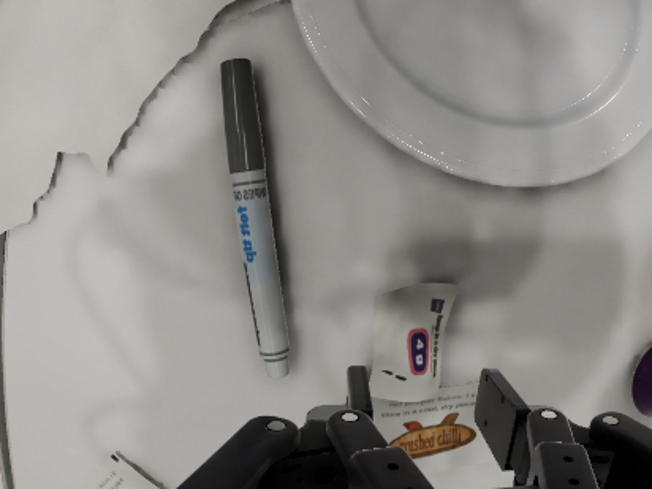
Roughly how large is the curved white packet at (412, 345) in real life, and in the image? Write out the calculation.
Actual size ≈ 5.3 cm
Endpoints: (410, 401), (416, 283)
Apparent size = √((416 − 410)² + (401 − 283)²) = 118 px
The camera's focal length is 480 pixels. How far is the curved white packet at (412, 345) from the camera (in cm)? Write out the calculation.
Depth = focal length × actual size / apparent size = 480 × 5.3 / 118 = 21.6 cm
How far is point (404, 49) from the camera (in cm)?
18.4
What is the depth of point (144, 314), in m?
0.20
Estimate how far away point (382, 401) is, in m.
0.21
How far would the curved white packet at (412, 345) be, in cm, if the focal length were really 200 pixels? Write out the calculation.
Depth = focal length × actual size / apparent size = 200 × 5.3 / 118 = 9.0 cm
